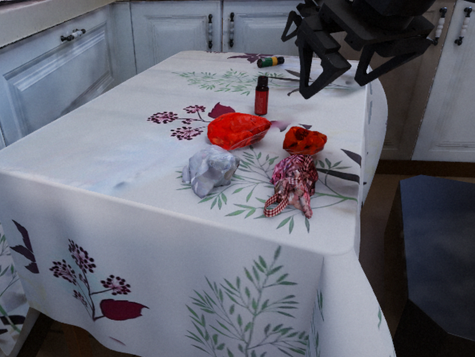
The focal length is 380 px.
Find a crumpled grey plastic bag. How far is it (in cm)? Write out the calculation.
Pixel: (218, 162)
Endpoints: (189, 161), (230, 183)
Size in pixels = √((230 − 189)² + (183 − 161)²) = 47 px
Real size ≈ 6.4 cm
Distance from the camera = focal length × real size ÷ size in pixels = 380 × 6.4 ÷ 47 = 51.7 cm
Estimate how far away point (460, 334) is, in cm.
69.5
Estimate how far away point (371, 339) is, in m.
0.379
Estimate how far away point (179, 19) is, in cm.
146.4
